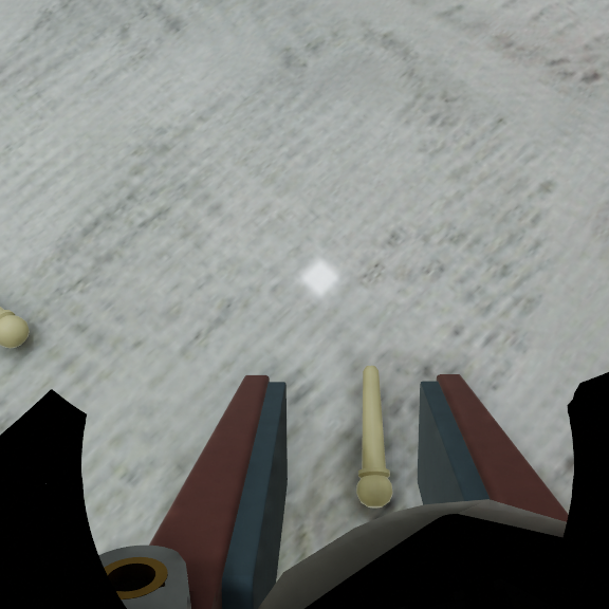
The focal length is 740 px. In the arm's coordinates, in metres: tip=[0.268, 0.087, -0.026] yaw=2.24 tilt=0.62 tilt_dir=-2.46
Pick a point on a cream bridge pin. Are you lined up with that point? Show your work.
Cream bridge pin: at (380, 490)
Spot straight below the gripper: (349, 466)
Gap right in the picture ≈ 0.005 m
Gap up in the picture ≈ -0.007 m
Picture right, in the arm's axes = (cos(yaw), sin(yaw)) = (cos(2.24), sin(2.24)) = (-0.620, 0.784)
Picture up, in the arm's axes = (-sin(yaw), cos(yaw)) = (-0.784, -0.620)
Move = gap right × picture right + gap up × picture up = 0.005 × (-0.620, 0.784) + (-0.007) × (-0.784, -0.620) = (0.002, 0.008) m
Goal = tip + move = (0.268, 0.087) + (0.002, 0.008) = (0.270, 0.095) m
Distance to move = √(0.002² + 0.008²) = 0.008 m
Lined up (within 0.02 m)? 0.008 < 0.02, so yes
